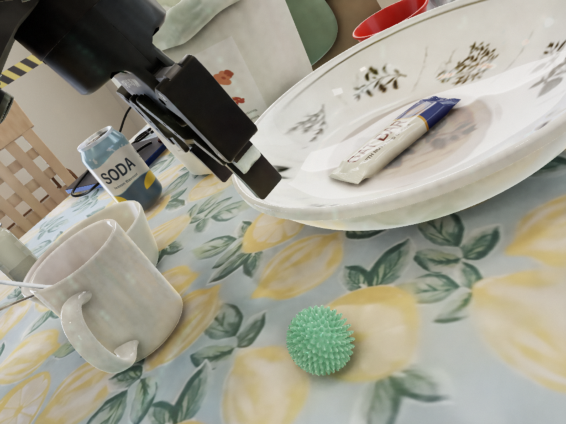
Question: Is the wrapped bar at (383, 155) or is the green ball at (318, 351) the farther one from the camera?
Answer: The wrapped bar.

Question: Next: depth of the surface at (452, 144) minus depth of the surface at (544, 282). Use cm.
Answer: 13.0 cm.

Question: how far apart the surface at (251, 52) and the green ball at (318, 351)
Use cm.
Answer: 36.5 cm.

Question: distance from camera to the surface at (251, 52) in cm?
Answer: 52.4 cm.

